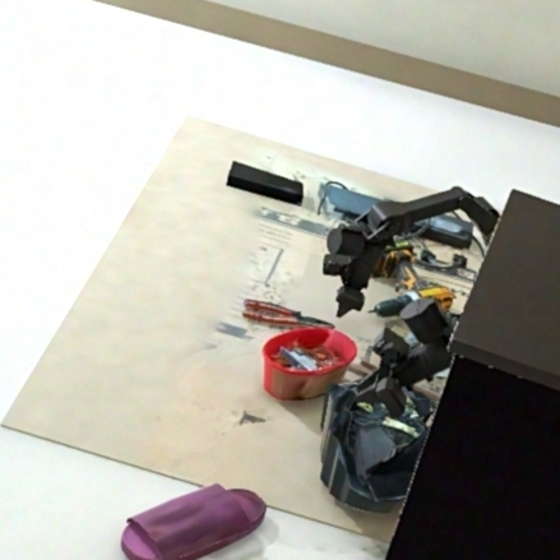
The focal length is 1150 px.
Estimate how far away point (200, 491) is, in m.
2.026
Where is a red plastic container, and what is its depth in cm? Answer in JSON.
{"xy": [272, 378], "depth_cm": 235.9}
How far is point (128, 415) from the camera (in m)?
2.232
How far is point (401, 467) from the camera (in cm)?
216.1
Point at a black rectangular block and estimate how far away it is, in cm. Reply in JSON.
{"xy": [290, 190], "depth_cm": 310.0}
